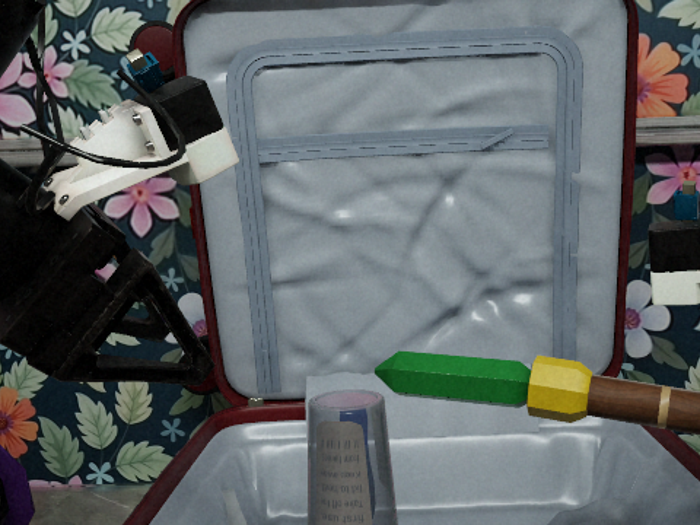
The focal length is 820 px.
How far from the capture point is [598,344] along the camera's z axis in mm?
829

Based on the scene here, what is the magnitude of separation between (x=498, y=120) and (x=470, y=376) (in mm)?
330

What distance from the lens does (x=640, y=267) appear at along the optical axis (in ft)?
3.059

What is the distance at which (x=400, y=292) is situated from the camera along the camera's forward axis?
837mm

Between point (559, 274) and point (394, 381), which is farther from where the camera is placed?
point (559, 274)

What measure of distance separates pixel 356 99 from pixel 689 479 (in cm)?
43.5

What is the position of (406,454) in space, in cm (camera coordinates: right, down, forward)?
(5.5, 18.9, 80.9)

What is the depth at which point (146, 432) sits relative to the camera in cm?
99.3

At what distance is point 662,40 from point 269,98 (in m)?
0.454

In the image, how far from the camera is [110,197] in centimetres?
97.5

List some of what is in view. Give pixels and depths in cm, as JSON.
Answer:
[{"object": "brown rod", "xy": [547, 395], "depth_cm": 50.4}, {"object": "crystal", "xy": [423, 382], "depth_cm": 53.9}]

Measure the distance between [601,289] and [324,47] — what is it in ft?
1.175

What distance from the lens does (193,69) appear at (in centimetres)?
75.3

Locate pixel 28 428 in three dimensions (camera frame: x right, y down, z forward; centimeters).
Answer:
(-38.3, 19.8, 100.4)

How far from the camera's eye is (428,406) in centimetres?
81.8

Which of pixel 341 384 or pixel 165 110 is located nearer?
pixel 165 110

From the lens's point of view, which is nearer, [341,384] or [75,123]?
[341,384]

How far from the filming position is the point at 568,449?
31.50 inches
